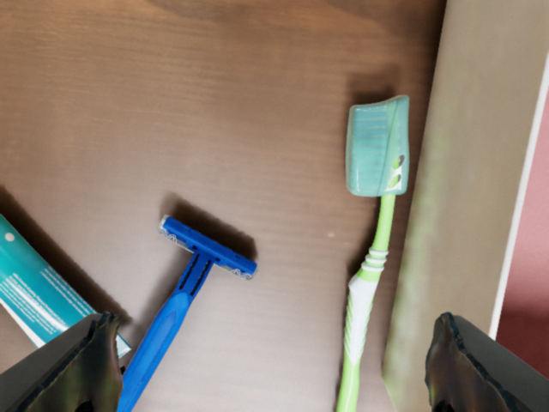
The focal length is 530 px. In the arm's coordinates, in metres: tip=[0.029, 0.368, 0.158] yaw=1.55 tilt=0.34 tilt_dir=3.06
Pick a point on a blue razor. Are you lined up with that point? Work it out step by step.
Blue razor: at (202, 260)
Spot straight below the gripper: (267, 212)
Error right in the picture ≈ -0.026 m
Error up in the picture ≈ -0.018 m
Picture right, in the arm's axes = (cos(yaw), sin(yaw)) = (cos(1.55), sin(1.55)) = (0.021, 1.000)
Picture up, in the arm's axes = (-sin(yaw), cos(yaw)) = (-1.000, 0.021)
Move = error right × picture right + error up × picture up = -0.026 × (0.021, 1.000) + (-0.018) × (-1.000, 0.021) = (0.017, -0.026) m
Target = tip + move = (0.029, 0.368) + (0.017, -0.026) = (0.046, 0.342) m
Distance to move = √(0.017² + (-0.026)²) = 0.031 m
Lined up (within 0.02 m)? 0.031 ≥ 0.02, so no
